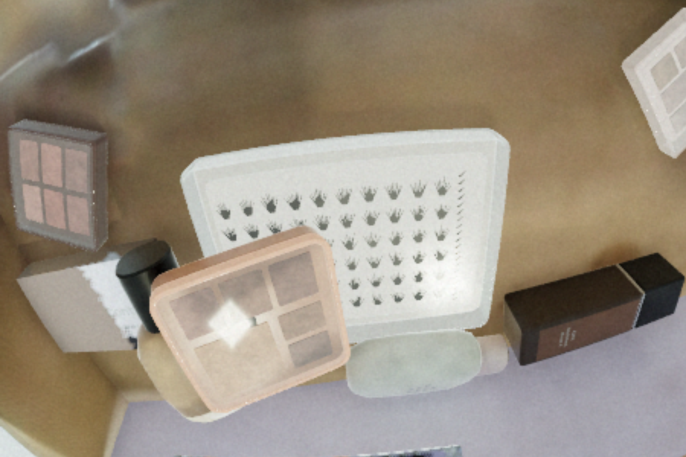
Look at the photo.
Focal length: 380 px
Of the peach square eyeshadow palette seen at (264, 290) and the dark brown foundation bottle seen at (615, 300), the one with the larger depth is the dark brown foundation bottle.
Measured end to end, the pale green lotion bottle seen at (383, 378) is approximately 2.7 in.
